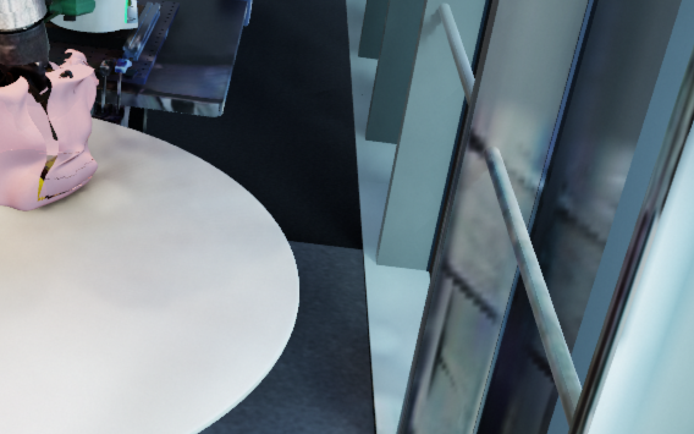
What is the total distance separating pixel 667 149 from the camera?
1.135 meters

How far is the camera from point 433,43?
3122 mm

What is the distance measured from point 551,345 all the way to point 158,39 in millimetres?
990

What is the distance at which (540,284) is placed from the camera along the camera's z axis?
1.734 metres

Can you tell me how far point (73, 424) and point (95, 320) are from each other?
0.186m

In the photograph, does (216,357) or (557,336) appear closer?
(216,357)

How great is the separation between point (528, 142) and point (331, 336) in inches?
44.40

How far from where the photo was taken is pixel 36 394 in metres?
1.118

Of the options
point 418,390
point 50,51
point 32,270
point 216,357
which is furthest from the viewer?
point 418,390

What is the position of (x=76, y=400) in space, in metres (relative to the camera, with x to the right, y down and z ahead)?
(-0.288, 0.195, 1.121)

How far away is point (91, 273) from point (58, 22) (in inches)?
30.38

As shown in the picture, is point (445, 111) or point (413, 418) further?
point (445, 111)

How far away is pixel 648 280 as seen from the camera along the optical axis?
3.841ft

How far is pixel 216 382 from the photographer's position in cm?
118.7

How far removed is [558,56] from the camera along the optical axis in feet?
6.916

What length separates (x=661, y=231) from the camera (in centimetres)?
114.1

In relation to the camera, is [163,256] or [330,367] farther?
[330,367]

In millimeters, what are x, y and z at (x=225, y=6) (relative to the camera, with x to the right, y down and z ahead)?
(-272, -469, 2348)

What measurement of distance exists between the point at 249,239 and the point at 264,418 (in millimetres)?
1366

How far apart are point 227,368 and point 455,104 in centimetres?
212.5

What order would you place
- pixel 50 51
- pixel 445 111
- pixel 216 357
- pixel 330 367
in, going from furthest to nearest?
pixel 445 111, pixel 330 367, pixel 50 51, pixel 216 357

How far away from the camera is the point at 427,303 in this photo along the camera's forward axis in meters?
2.428

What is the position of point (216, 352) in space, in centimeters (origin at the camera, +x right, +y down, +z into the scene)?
(-15.3, 15.9, 123.4)
